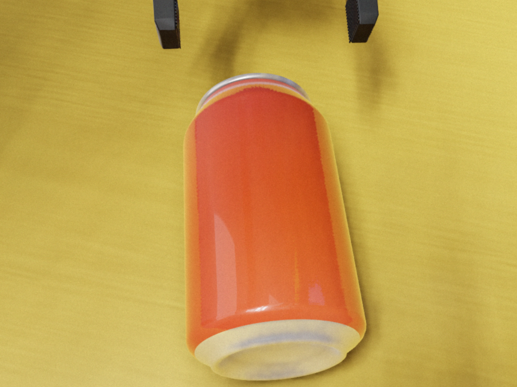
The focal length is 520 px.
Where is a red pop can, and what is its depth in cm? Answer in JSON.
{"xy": [263, 294], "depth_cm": 16.5}
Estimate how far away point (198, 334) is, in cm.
17.4
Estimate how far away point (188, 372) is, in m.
0.216
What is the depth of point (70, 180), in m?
0.260
